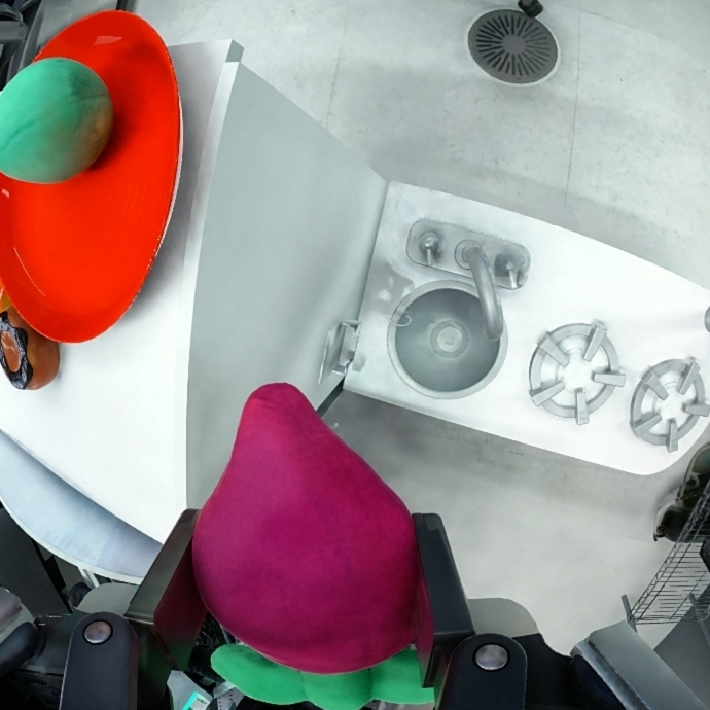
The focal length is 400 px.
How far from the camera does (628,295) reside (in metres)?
0.443

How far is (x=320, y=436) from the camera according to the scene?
0.258 ft

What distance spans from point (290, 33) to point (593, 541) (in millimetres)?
1737

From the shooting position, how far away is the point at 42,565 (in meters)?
0.598

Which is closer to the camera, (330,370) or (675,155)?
(330,370)

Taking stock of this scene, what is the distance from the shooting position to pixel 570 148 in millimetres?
765

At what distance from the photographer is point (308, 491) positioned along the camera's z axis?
7.2cm

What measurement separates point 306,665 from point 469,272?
47.0 cm

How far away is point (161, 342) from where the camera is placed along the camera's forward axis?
0.184 metres

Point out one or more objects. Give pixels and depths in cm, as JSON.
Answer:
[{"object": "mint green ball", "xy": [69, 106], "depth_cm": 11.4}, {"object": "beetroot plushie", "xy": [284, 559], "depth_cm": 6.7}, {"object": "brown round donut toy", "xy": [28, 352], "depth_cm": 18.7}]

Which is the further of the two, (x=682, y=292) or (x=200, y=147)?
(x=682, y=292)

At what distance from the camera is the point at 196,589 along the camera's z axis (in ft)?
0.240

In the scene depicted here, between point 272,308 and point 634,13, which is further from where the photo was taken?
point 634,13

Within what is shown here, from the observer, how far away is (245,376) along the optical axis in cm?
25.0

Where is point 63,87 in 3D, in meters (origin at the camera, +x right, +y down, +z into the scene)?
(-0.121, -0.112, 0.109)

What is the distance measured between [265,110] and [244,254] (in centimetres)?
7.7

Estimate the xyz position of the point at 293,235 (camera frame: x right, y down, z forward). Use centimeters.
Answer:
(-4.1, -8.1, 25.9)

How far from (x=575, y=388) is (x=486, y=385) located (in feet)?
0.417
